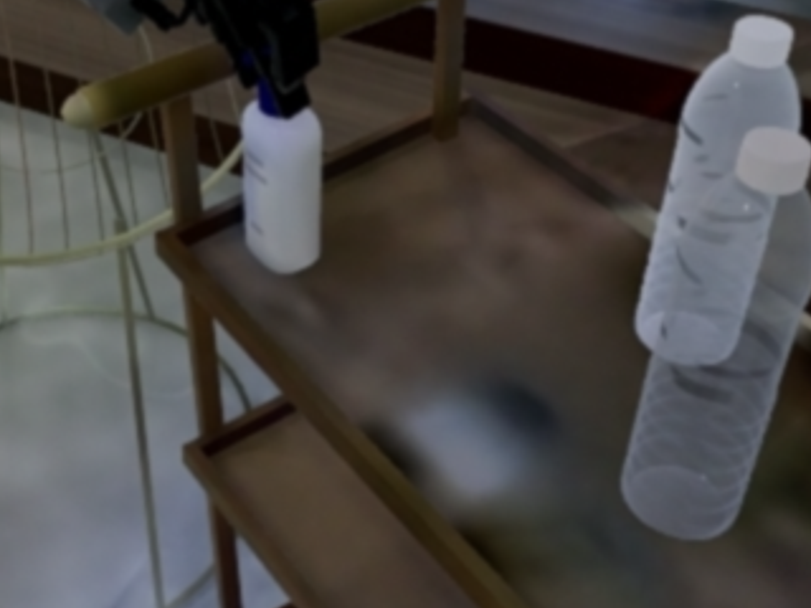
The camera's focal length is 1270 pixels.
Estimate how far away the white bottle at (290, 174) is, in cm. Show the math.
Physical span ≈ 5.2 cm
Endpoints: (243, 174), (321, 174)
Span in the image = 321 - 243 = 78 px
Depth = focal length · physical span / span in the image = 1270 · 5.2 / 78 = 84.7 cm
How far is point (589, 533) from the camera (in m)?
0.69
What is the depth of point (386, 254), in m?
0.89
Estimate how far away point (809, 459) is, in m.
0.73
